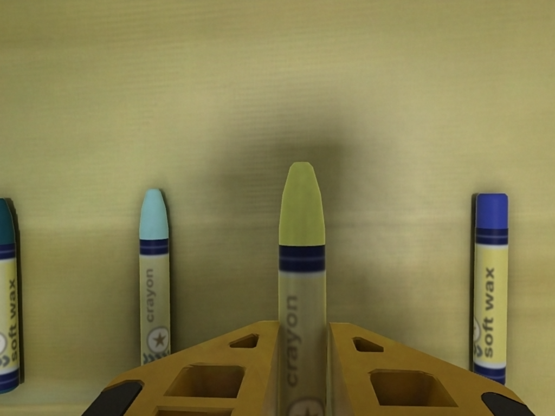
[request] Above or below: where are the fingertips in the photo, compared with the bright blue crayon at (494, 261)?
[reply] below
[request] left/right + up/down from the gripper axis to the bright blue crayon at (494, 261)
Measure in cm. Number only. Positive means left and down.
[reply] (-6.5, 1.3)
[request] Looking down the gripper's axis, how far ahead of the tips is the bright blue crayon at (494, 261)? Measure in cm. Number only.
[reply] 4.9
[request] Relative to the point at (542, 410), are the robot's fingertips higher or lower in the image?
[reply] higher
